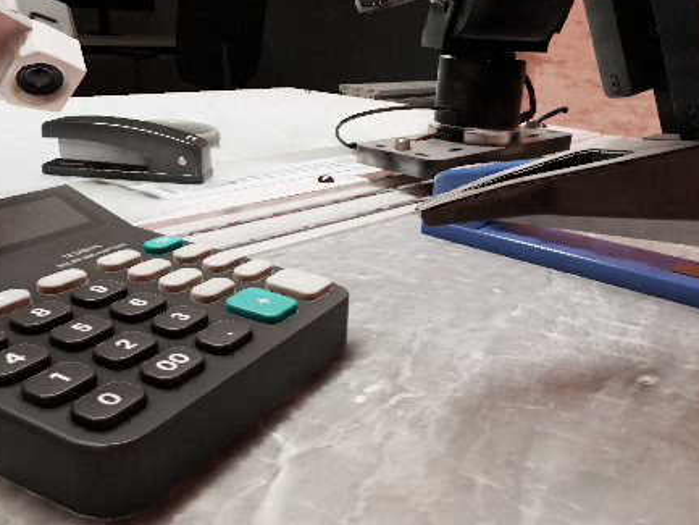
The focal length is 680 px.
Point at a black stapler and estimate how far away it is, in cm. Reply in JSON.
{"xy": [160, 152], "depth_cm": 42.1}
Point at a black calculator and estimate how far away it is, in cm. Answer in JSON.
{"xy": [20, 386], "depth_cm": 16.0}
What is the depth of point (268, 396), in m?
0.193
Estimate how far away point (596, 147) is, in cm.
21.7
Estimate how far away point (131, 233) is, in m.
0.265
